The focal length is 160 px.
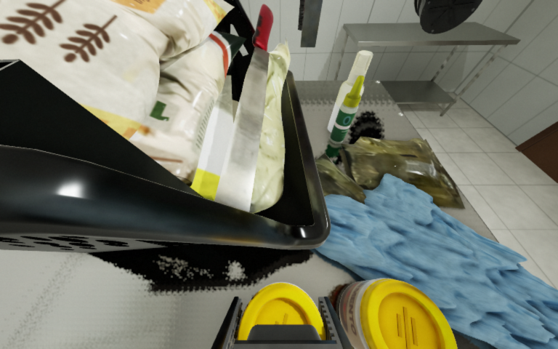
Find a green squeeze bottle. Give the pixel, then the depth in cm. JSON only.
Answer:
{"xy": [345, 116], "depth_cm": 24.1}

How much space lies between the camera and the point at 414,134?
0.996 feet

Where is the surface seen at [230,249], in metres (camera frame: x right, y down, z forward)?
(-0.056, 0.087, 0.191)

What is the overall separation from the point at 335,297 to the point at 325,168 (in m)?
0.156

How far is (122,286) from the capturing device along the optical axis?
17.1cm

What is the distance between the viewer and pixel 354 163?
0.250 m

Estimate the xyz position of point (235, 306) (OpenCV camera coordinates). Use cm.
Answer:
(-3.0, 9.0, 11.3)

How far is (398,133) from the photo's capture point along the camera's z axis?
0.305 meters

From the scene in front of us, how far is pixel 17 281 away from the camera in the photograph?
0.574 ft

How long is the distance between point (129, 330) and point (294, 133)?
10.42 inches

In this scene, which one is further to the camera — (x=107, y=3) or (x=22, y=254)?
(x=22, y=254)

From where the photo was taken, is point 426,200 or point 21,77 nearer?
point 21,77

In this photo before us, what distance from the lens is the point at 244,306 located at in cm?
16.1

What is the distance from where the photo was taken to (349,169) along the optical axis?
0.257 metres

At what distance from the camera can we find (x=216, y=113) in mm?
210

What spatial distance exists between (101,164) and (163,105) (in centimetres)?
9.0

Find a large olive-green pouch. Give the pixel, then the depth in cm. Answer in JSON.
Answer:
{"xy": [415, 165], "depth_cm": 23.7}

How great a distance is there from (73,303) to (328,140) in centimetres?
37.3

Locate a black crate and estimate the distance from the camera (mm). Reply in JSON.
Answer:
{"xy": [39, 126], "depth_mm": 49}

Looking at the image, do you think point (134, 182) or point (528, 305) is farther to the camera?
point (528, 305)

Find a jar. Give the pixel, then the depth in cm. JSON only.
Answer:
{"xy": [354, 332], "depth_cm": 12.4}

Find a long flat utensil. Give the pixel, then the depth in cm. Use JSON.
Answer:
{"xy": [252, 94], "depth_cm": 18.1}
